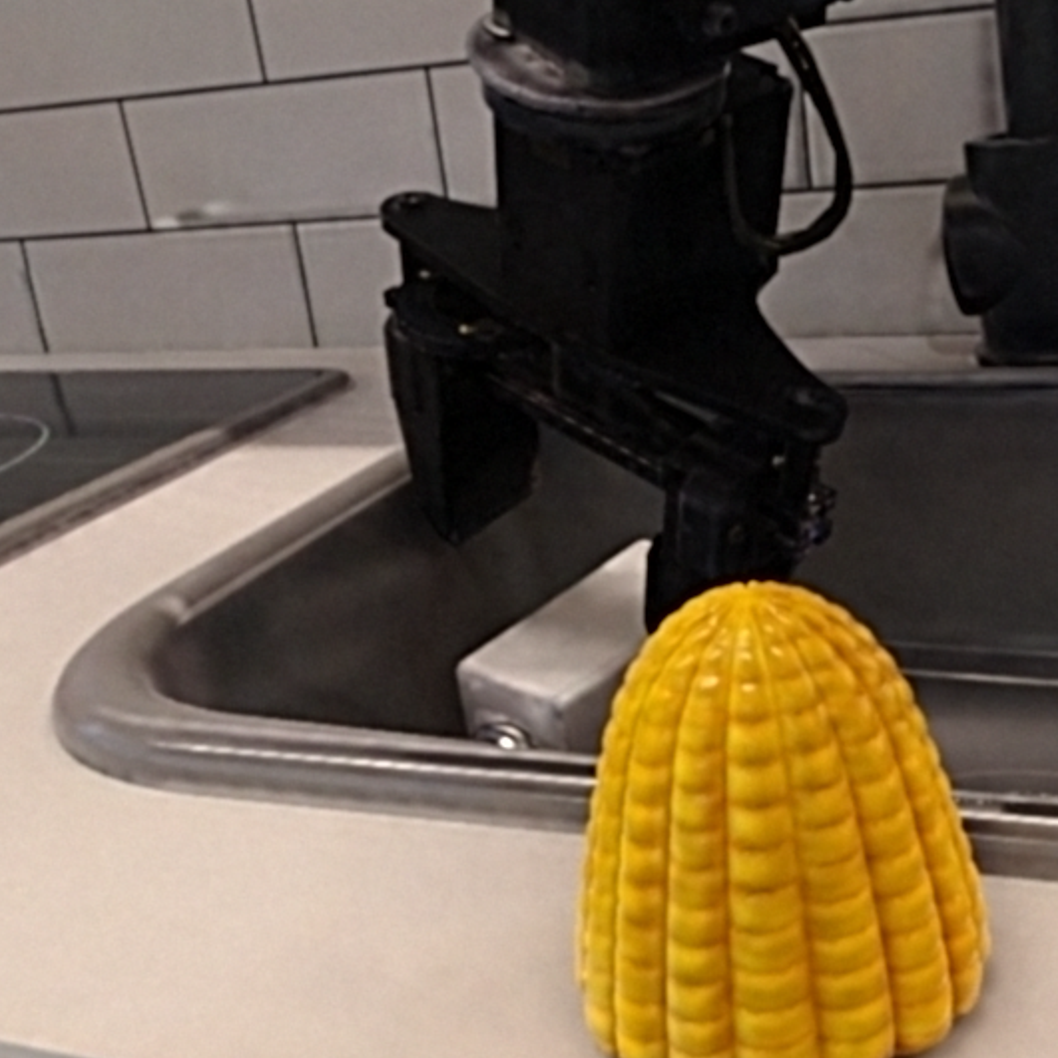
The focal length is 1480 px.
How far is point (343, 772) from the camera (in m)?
0.183
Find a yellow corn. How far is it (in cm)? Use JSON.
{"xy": [792, 829], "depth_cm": 12.3}
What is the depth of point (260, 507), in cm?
30.6
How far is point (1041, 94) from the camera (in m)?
0.320
